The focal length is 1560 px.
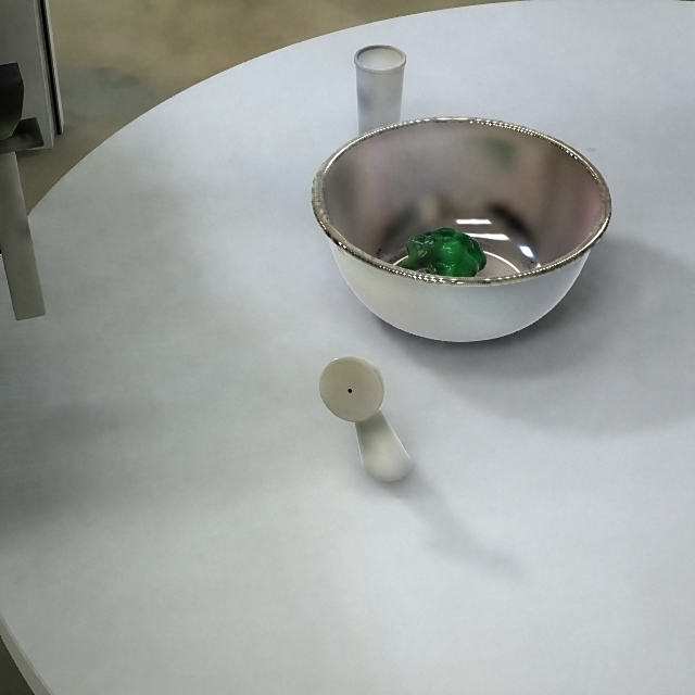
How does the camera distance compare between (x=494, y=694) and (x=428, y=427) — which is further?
(x=428, y=427)

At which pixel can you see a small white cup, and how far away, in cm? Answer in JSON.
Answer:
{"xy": [376, 103], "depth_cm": 108.6}

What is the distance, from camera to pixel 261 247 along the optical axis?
103.9 cm

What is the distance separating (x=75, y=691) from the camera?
2.467 feet

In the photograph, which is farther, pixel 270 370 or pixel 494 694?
pixel 270 370

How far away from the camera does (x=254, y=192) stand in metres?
1.09

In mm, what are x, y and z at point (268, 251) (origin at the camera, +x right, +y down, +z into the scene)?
(-52, -64, 1035)

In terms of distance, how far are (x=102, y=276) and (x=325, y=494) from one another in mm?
249

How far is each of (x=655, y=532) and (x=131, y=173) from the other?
18.72 inches

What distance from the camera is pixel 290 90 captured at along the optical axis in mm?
1200

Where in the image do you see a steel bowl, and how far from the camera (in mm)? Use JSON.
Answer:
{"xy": [463, 185], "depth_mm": 1041}

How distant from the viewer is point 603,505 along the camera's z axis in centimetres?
85.1

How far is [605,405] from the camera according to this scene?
3.004ft

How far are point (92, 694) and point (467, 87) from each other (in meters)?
0.62

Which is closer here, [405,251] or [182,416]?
[182,416]

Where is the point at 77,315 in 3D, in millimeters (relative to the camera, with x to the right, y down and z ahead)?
(-170, -20, 981)

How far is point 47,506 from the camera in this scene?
0.85 m

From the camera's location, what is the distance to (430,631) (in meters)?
0.78

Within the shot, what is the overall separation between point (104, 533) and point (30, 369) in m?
0.15
